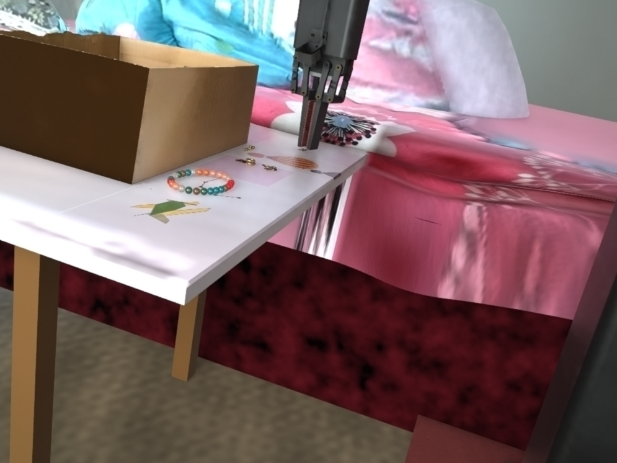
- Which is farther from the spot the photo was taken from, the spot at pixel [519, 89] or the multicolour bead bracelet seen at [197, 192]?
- the spot at pixel [519, 89]
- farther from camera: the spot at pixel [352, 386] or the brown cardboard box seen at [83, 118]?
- the spot at pixel [352, 386]
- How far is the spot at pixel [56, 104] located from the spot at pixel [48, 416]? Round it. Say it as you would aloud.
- thirty-four centimetres
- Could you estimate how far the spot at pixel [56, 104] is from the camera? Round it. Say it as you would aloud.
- sixty-four centimetres
